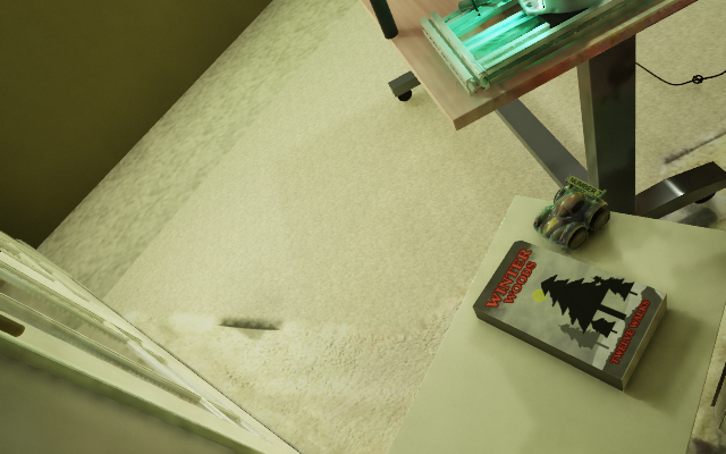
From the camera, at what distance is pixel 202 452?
64.9 centimetres

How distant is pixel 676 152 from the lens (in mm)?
1477

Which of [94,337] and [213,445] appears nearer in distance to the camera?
[213,445]

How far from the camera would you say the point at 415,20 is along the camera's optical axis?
1.11 meters

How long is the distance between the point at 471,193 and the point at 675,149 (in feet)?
2.04

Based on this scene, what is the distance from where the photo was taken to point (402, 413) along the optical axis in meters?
1.34

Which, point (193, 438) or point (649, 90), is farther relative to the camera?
point (649, 90)

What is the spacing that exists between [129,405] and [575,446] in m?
0.53

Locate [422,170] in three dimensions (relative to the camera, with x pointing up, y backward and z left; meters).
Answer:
(0.214, -1.866, -0.226)

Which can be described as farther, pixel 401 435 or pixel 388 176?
pixel 388 176

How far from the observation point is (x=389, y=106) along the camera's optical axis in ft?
7.19

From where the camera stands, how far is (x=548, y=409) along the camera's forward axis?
51.0 centimetres

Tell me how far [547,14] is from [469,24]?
17.4 cm

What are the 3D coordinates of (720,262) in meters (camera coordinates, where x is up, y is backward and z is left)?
(-0.038, -0.527, -0.384)

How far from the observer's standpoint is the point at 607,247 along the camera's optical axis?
1.930ft

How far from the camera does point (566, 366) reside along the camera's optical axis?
52.8cm

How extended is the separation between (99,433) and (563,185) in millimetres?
1299
